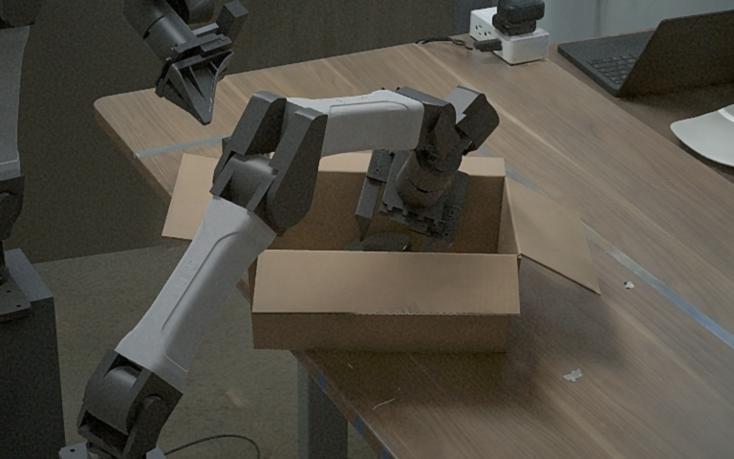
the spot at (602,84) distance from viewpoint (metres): 2.97
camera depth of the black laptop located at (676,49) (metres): 2.85
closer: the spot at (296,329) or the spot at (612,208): spot at (296,329)
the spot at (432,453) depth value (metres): 1.97
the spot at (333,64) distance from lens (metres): 2.92
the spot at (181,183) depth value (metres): 2.20
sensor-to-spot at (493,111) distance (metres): 2.14
